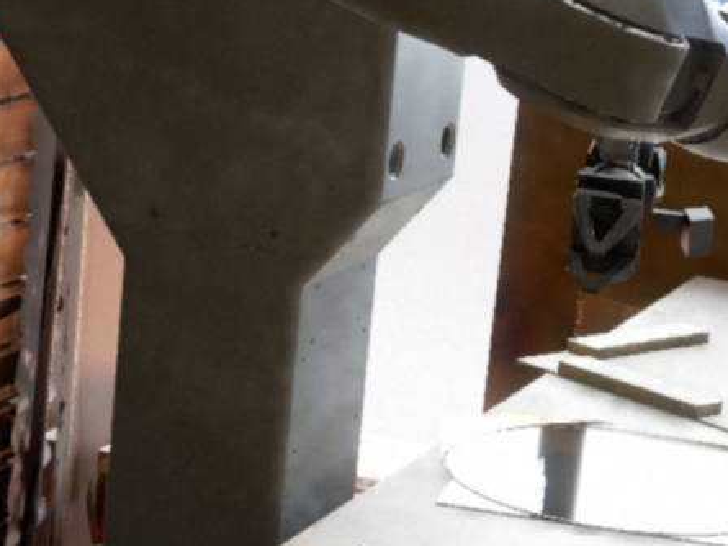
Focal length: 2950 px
farther object (the spot at column 94, row 523 | the round mirror located at column 516, row 465) - the spot at column 94, row 523
d(the round mirror located at column 516, row 465, the spot at column 267, row 231) - 1.2 ft
the spot at column 607, row 522 depth value - 7.9 ft
additional distance the spot at column 699, row 246 beyond the spot at column 267, row 231 - 1.8 ft
viewer distance to the spot at column 92, row 33 - 7.8 ft
